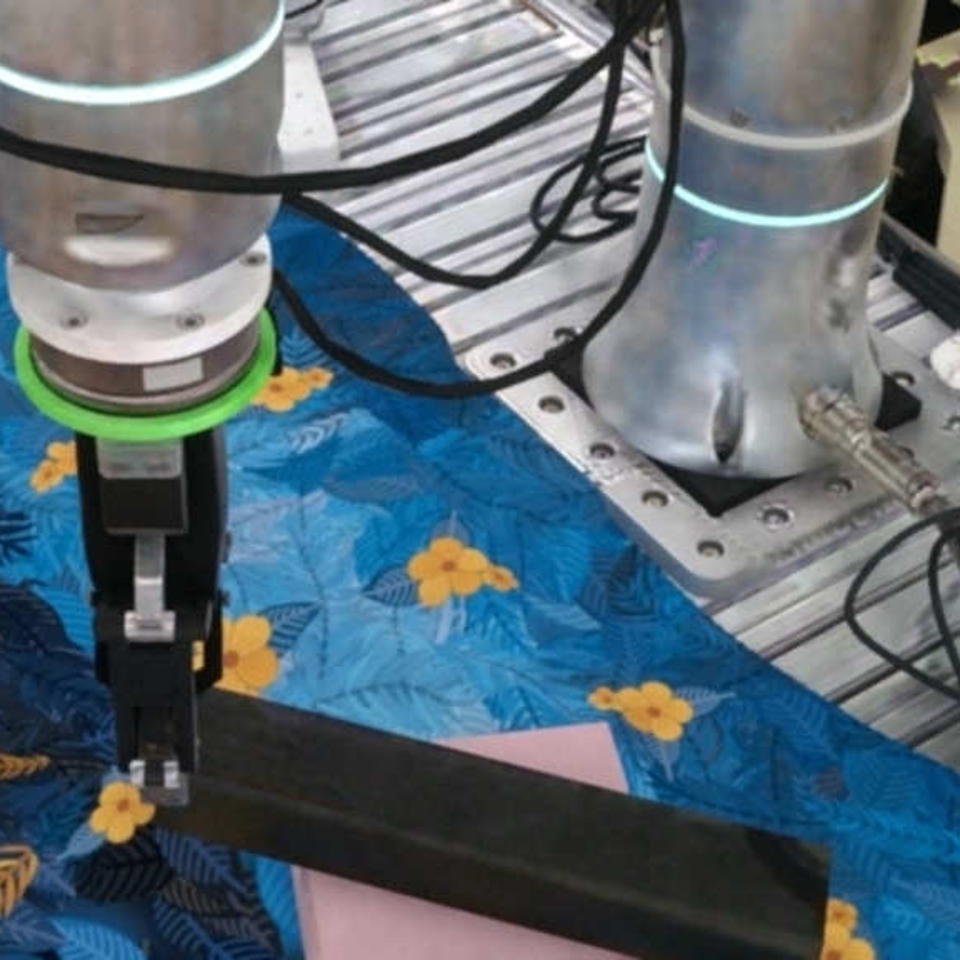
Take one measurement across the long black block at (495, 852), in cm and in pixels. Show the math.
Physical size ~ 6.3 cm
Edges: (479, 914), (518, 765)
Size in pixels = sqrt((518 - 479)**2 + (914 - 765)**2) = 154 px
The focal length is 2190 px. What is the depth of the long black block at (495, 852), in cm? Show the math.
Depth = focal length * physical size / size in pixels = 2190 * 6.3 / 154 = 89.6 cm
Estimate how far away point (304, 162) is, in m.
1.387
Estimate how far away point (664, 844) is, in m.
0.873
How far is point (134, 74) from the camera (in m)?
0.629
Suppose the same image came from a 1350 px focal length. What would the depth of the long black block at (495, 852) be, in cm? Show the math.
Depth = focal length * physical size / size in pixels = 1350 * 6.3 / 154 = 55.2 cm
